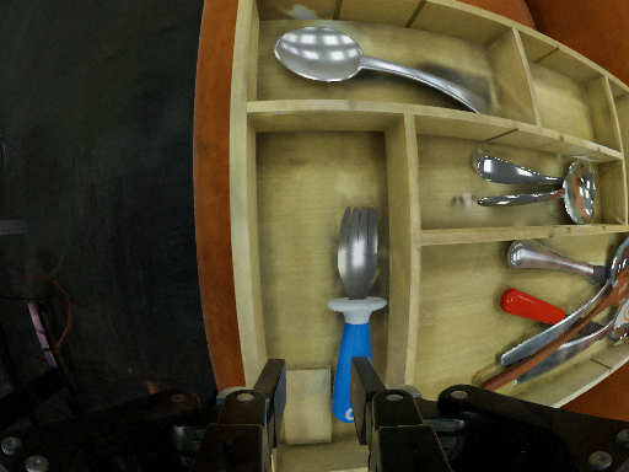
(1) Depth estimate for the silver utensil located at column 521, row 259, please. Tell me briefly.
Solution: Roughly 15.9 cm from the viewpoint.
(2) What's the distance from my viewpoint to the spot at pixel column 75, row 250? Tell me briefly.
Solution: Depth: 71.8 cm.
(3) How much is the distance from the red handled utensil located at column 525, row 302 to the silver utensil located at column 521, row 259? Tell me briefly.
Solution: Roughly 3.2 cm in a straight line.
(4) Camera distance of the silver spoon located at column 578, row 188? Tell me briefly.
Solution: Depth: 16.4 cm.
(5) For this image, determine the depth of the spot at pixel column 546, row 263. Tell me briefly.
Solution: I'd estimate 16.4 cm.
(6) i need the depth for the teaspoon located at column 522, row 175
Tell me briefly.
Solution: 15.9 cm, roughly.
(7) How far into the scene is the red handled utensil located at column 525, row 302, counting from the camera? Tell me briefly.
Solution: That's 16.0 cm.
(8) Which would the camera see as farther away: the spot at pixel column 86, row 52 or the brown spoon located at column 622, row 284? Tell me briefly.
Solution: The spot at pixel column 86, row 52.
